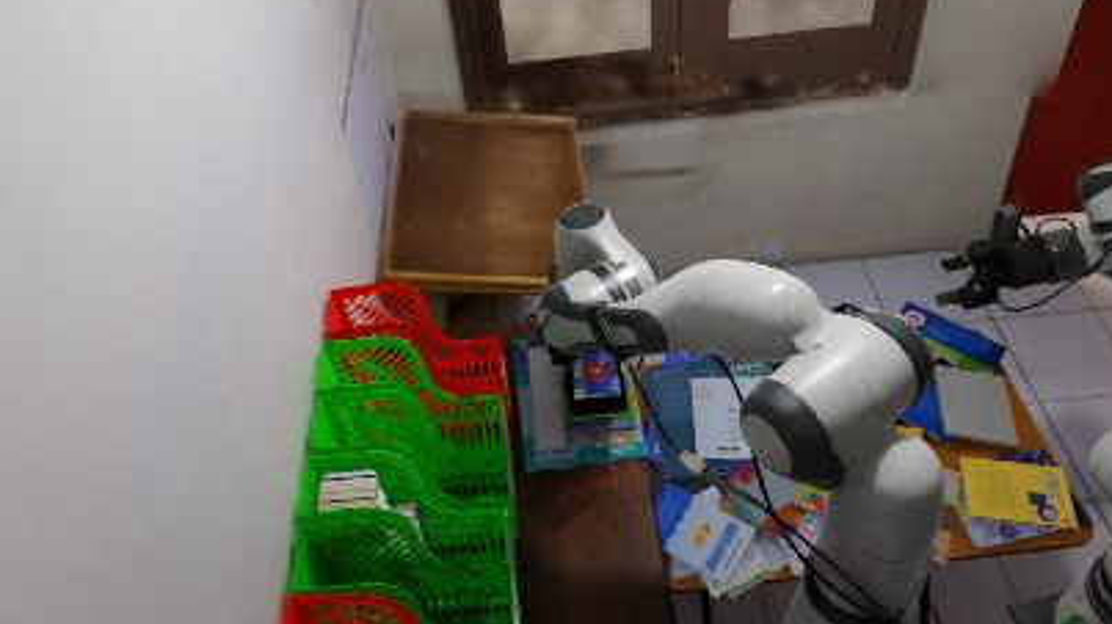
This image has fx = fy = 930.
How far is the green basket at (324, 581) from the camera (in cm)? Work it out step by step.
Actual span ≈ 30.5 cm
Edges: (298, 539), (521, 623)
Span in the image = √((521 − 298)² + (623 − 539)²) = 238 px
Depth = focal length × actual span / span in the image = 930 × 30.5 / 238 = 119.2 cm
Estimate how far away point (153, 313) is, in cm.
81.8
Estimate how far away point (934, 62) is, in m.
2.449
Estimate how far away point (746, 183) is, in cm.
269.6
